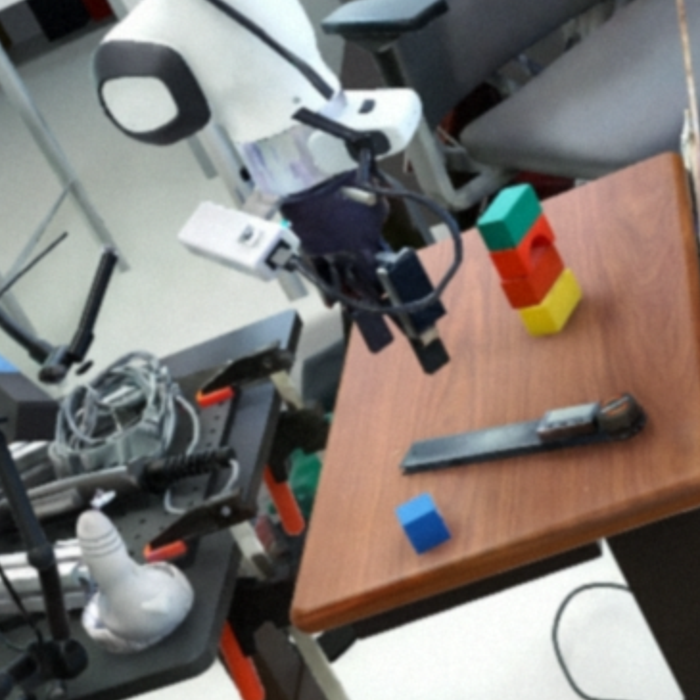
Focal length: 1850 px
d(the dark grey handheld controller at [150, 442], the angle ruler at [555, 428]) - 0.48m
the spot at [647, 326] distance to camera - 1.54m
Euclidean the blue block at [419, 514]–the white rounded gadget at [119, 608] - 0.27m
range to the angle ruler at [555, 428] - 1.43m
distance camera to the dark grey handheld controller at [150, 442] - 1.75m
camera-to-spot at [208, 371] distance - 1.88m
